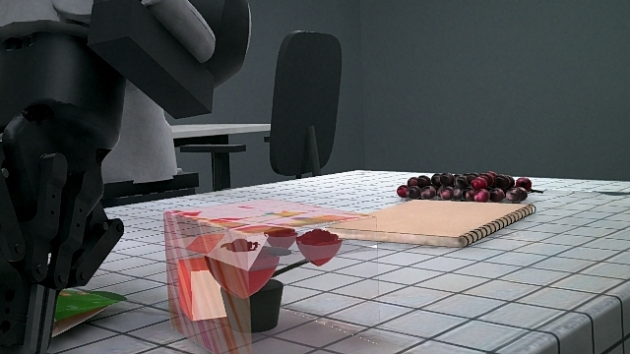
1. Next: depth of pixel (95,276) minus depth of the clear plastic box at (283,290). Report lengths in cm.
Just about 23.7 centimetres.
2. Please determine how far apart the clear plastic box at (283,290) and the brown spiral notebook at (403,217) are. Report lengths in cm.
They're about 42.4 centimetres apart.
3. How much farther from the camera is pixel (118,190) than pixel (476,347)? Report lengths in cm.
The gap is 74.5 centimetres.
4. Depth of the brown spiral notebook at (403,217) from the viewer? Report lengths in cm.
Its depth is about 79.7 centimetres.
5. distance camera pixel (119,172)
Report lengths in cm.
Its depth is about 117.9 centimetres.
